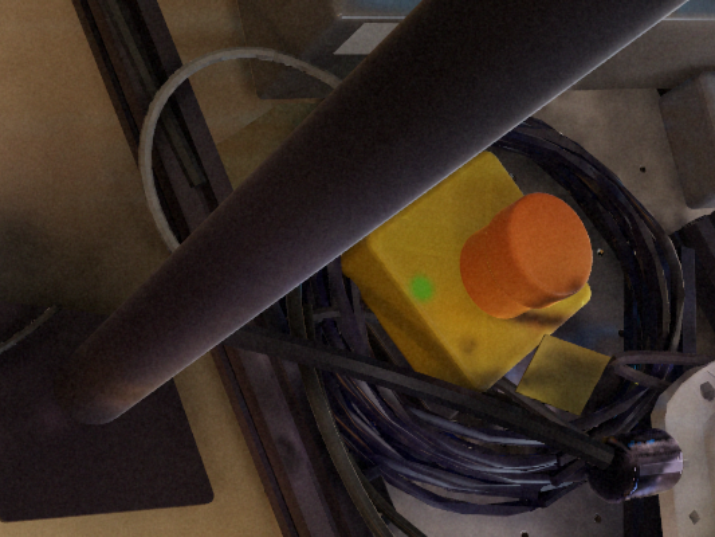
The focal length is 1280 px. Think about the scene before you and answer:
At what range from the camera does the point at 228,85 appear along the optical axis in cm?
56.2

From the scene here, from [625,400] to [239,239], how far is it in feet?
0.969

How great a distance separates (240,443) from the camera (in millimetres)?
517

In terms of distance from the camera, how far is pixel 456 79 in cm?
22.4

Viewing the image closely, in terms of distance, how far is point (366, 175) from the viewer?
0.855 ft

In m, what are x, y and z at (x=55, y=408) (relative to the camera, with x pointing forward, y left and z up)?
(0.481, 0.114, -0.053)

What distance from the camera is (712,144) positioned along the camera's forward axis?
0.629 metres

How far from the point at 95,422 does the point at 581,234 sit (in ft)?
0.642

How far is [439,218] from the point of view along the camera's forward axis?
0.510 meters

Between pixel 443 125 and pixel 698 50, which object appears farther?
pixel 698 50

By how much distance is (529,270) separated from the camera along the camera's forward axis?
47.0 cm

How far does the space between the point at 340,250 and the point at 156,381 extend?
0.141m

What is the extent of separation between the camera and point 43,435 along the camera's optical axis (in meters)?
0.476

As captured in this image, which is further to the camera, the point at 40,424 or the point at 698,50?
the point at 698,50

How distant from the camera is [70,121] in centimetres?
52.3

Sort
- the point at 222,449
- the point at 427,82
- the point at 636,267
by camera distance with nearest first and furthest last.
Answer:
the point at 427,82 → the point at 222,449 → the point at 636,267

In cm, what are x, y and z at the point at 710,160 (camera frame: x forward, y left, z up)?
(63.2, -17.3, 5.3)

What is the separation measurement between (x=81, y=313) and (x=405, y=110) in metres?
0.287

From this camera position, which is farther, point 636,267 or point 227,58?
point 636,267

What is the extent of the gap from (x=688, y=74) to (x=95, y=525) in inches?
14.56

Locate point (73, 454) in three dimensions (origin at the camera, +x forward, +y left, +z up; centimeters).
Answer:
(47.9, 10.7, -7.0)

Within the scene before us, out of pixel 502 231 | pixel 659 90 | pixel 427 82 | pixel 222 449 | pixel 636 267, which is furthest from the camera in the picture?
pixel 659 90

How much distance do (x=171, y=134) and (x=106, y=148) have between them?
0.042 m
